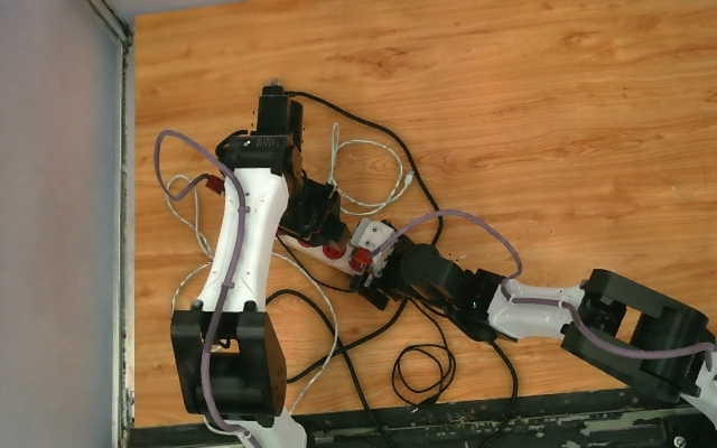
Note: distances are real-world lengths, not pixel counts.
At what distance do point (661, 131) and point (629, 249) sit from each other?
0.641ft

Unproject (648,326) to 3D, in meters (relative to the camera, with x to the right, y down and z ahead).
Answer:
(0.291, 0.103, 0.766)

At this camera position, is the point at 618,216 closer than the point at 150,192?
Yes

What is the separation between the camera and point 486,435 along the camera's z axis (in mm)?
1084

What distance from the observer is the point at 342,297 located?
1.165m

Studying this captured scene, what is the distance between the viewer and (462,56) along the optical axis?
124.7cm

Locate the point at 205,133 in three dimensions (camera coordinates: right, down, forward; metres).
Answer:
(-0.254, -0.150, 1.266)

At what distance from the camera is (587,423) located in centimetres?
107.2

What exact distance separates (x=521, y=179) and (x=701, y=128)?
0.933ft

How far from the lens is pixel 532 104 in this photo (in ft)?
3.970

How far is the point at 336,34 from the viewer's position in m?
1.286

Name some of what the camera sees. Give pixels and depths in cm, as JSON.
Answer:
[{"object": "thick black cable", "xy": [394, 318], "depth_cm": 113.3}]

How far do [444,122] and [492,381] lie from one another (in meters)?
0.411

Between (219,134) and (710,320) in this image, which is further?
(219,134)

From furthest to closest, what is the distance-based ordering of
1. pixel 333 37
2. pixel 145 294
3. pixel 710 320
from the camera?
pixel 333 37 → pixel 145 294 → pixel 710 320

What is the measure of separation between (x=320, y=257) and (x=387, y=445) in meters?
0.291

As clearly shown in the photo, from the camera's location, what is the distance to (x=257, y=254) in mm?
754

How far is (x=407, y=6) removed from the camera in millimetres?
1284
